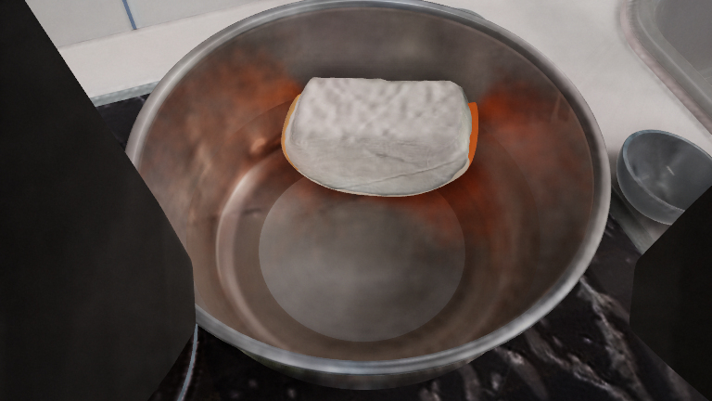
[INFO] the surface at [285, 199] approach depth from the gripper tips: 0.105 metres
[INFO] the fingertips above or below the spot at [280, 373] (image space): above
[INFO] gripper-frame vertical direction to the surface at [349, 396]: down
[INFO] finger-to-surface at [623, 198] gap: 0.141 metres
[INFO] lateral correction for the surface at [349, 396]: left
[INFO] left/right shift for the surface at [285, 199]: left: 0.033 metres
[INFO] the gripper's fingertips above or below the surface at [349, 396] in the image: above
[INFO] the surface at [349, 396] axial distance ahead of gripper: 0.059 metres
